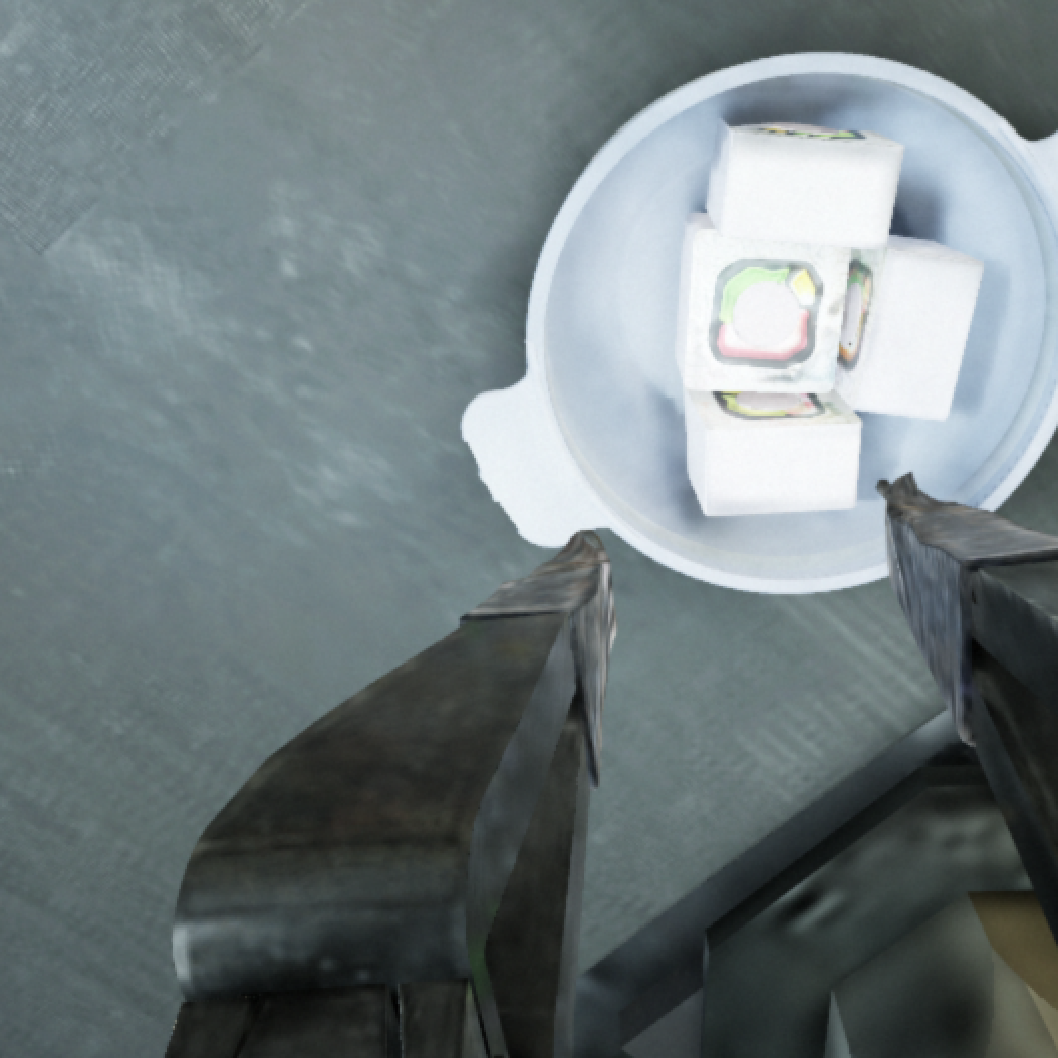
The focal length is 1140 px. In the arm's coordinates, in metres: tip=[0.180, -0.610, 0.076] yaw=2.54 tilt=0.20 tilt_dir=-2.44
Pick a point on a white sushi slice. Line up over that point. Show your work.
White sushi slice: pixel (789, 175)
Spot straight below the gripper: (655, 282)
Offset right in the image ~ 0.028 m
Offset up in the image ~ 0.028 m
Image right, in the arm's axes = (cos(yaw), sin(yaw)) = (cos(2.54), sin(2.54)) = (-0.824, 0.566)
Image up, in the arm's axes = (-sin(yaw), cos(yaw)) = (-0.566, -0.824)
Move = offset right * image right + offset up * image up = 0.028 * (-0.824, 0.566) + 0.028 * (-0.566, -0.824) = (-0.039, -0.007) m
New position = tip + move = (0.180, -0.610) + (-0.039, -0.007) = (0.141, -0.617) m
Distance to move = sqrt((-0.039)**2 + (-0.007)**2) = 0.040 m
Lined up to begin with (within 0.02 m)? 0.040 >= 0.02, so no
